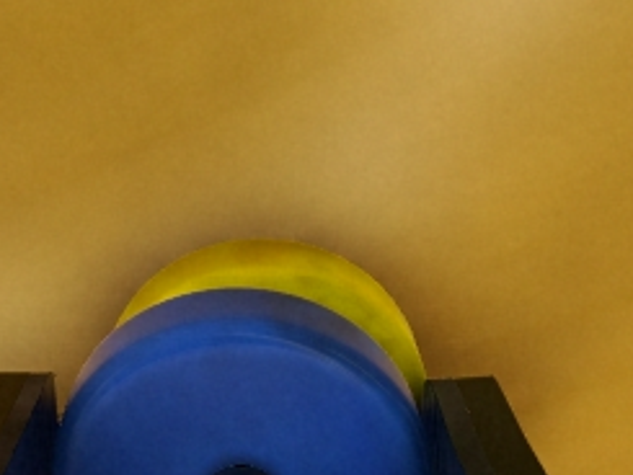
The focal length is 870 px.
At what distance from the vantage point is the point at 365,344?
85 mm

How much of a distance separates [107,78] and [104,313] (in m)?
0.027

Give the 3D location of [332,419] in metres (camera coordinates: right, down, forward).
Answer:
(0.001, 0.017, 0.083)

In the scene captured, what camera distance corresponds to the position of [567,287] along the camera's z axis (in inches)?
4.02

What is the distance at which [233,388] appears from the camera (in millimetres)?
81

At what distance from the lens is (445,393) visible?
0.279ft

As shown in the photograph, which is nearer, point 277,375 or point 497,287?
point 277,375

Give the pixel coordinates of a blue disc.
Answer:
[210, 391]

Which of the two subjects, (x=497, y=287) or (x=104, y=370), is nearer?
(x=104, y=370)

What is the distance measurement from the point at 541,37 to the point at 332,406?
1.69 inches

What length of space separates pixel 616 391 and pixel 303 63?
0.182 feet

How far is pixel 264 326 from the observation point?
80 mm

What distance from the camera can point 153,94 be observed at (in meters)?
0.090

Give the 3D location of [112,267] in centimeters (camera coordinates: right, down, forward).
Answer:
(-2.3, 0.3, 9.7)

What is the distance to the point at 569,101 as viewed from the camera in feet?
0.307

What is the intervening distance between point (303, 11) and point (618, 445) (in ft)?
0.219

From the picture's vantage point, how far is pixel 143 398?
0.081 meters
